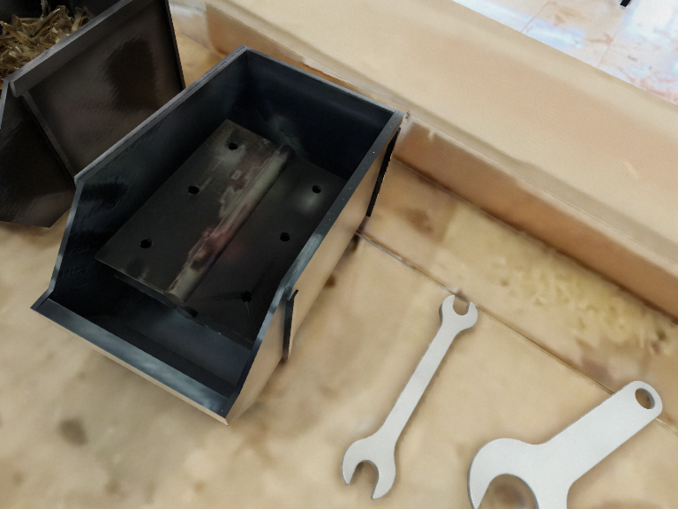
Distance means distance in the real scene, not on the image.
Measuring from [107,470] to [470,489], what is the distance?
148mm

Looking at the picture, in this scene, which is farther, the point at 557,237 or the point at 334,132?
the point at 557,237

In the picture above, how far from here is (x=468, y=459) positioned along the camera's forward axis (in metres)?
0.18

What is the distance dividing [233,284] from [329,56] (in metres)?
0.18

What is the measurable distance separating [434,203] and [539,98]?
0.310ft

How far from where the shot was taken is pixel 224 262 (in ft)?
0.54

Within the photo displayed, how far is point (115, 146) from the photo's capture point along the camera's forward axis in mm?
154

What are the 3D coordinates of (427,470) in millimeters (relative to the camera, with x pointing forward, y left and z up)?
(176, -38, -94)

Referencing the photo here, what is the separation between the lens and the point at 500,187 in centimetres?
24.3

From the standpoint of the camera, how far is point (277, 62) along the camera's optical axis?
197 mm

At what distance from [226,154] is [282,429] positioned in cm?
12.8

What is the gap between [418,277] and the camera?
0.750ft

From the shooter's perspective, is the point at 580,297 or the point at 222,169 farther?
the point at 580,297

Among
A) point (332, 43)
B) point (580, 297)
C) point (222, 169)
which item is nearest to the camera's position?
point (222, 169)

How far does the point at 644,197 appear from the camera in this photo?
8.81 inches

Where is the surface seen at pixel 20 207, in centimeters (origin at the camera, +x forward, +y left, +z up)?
(19.2, 15.1, 2.2)

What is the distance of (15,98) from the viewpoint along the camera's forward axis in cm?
17.1
